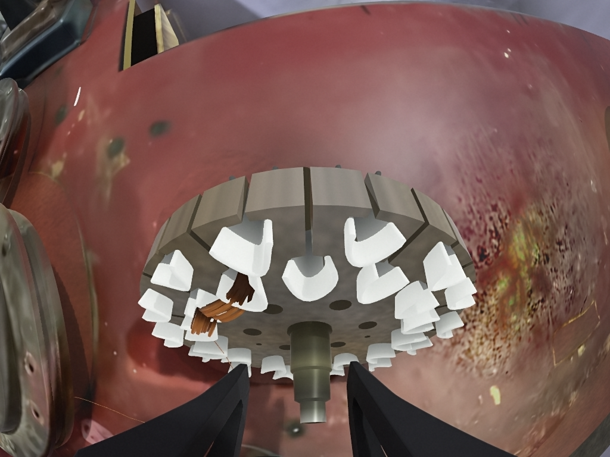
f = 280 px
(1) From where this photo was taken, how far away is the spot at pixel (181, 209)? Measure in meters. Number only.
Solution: 0.078
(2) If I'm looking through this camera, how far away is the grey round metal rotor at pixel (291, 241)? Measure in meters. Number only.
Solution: 0.070
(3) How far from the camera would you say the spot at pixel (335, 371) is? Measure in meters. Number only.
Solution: 0.149
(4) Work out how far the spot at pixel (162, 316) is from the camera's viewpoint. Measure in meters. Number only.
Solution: 0.086
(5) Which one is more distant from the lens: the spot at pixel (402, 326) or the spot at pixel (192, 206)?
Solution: spot at pixel (402, 326)
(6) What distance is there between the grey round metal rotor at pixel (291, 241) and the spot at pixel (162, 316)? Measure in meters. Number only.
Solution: 0.056
